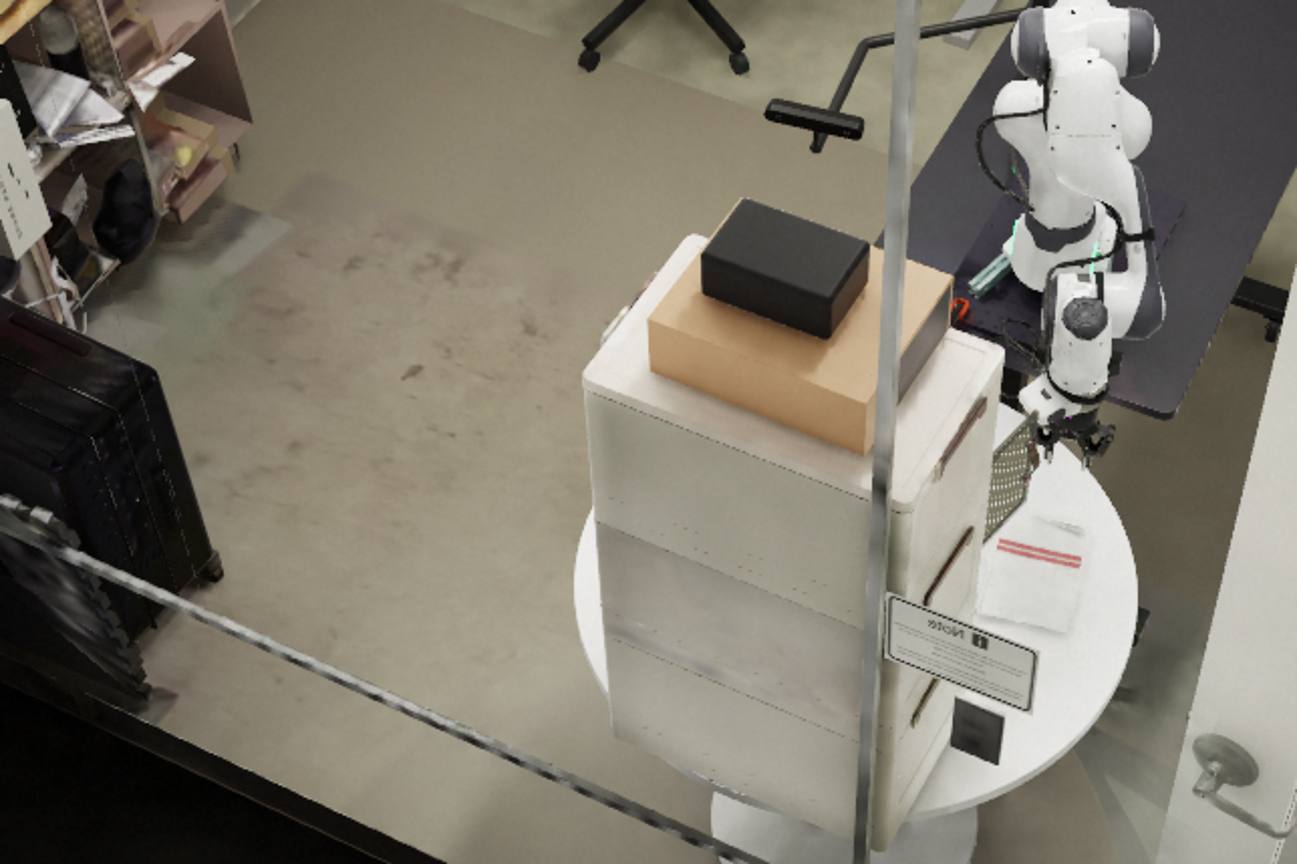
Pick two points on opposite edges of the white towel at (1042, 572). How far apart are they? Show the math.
True size ~ 15.9 cm
Opposite edges: (985, 559), (1081, 581)
Apparent size = sqrt((1081 - 985)**2 + (581 - 559)**2) = 98 px
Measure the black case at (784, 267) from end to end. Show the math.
True size ~ 19.8 cm
Opposite edges: (711, 240), (859, 295)
Apparent size = sqrt((859 - 711)**2 + (295 - 240)**2) = 158 px
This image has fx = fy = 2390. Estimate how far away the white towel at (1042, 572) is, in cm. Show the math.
Distance = focal length * true size / apparent size = 2390 * 15.9 / 98 = 387.8 cm
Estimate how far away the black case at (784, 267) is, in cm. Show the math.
Distance = focal length * true size / apparent size = 2390 * 19.8 / 158 = 299.5 cm
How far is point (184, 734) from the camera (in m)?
4.567
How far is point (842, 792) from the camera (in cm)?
346.6
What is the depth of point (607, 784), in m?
4.492
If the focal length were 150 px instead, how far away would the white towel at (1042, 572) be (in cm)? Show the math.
Distance = focal length * true size / apparent size = 150 * 15.9 / 98 = 24.3 cm
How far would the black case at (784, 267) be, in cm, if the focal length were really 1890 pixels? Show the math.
Distance = focal length * true size / apparent size = 1890 * 19.8 / 158 = 236.8 cm
